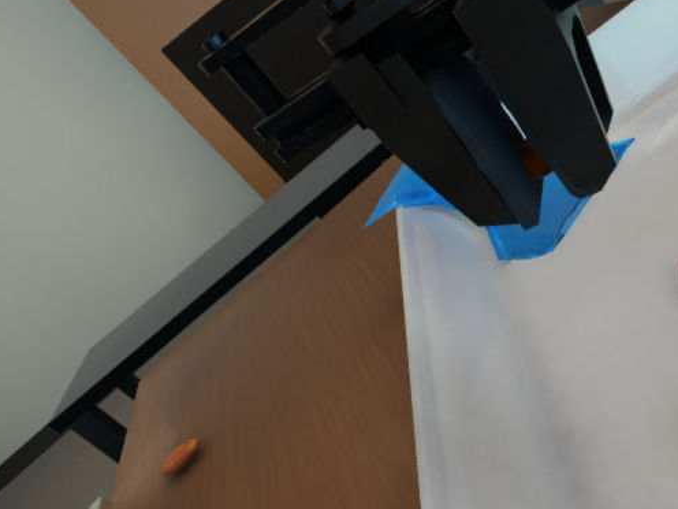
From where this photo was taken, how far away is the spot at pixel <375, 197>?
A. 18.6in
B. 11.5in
A
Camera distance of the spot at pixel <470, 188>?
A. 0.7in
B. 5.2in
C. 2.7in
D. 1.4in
B
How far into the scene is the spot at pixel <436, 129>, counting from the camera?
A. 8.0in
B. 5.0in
B
